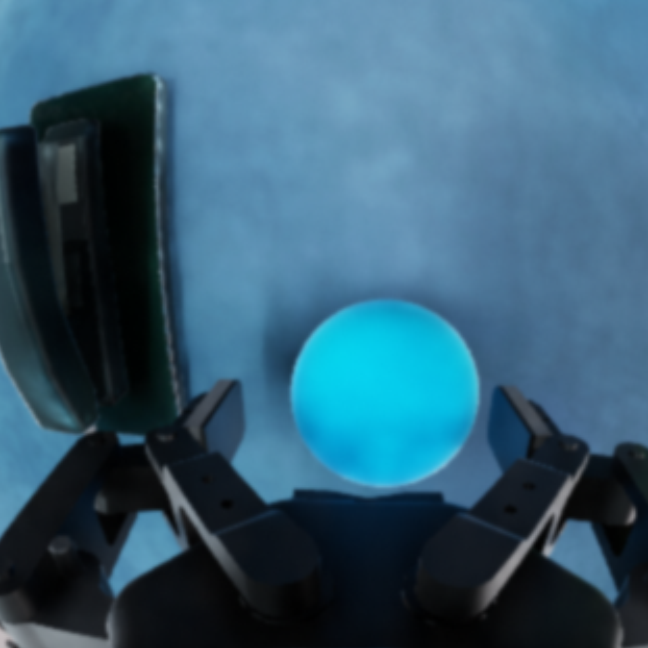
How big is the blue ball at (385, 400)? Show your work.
Actual size ≈ 5.8 cm
Edges: (385, 300), (385, 487)
Size in pixels = 487 - 300 = 187 px
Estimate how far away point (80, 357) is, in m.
0.14
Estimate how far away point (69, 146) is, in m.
0.13
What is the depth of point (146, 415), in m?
0.18
